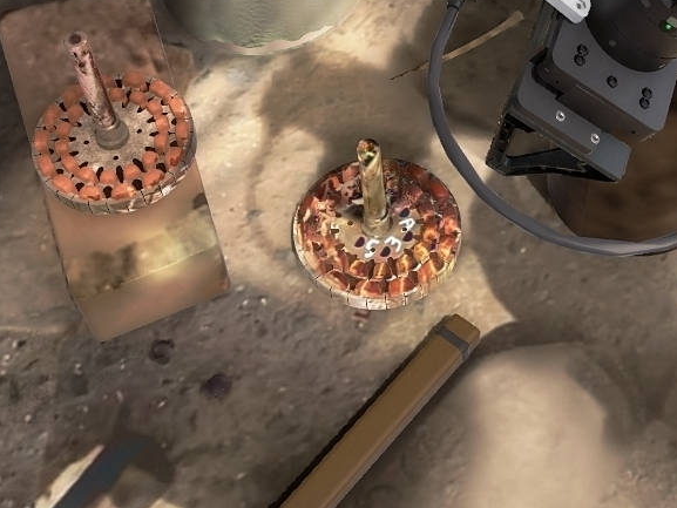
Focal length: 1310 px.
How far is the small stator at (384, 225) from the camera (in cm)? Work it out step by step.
Actual span ≈ 13.5 cm
Opposite edges: (320, 290), (435, 176)
Span in the image = √((435 − 320)² + (290 − 176)²) = 162 px
Depth = focal length × actual span / span in the image = 1310 × 13.5 / 162 = 109.2 cm
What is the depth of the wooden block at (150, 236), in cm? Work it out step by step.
Actual span ≈ 11.4 cm
Opposite edges: (62, 262), (213, 219)
Span in the image = √((213 − 62)² + (262 − 219)²) = 157 px
Depth = focal length × actual span / span in the image = 1310 × 11.4 / 157 = 95.1 cm
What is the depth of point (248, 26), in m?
1.114
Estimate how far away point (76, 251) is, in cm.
96.6
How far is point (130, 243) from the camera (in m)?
0.968
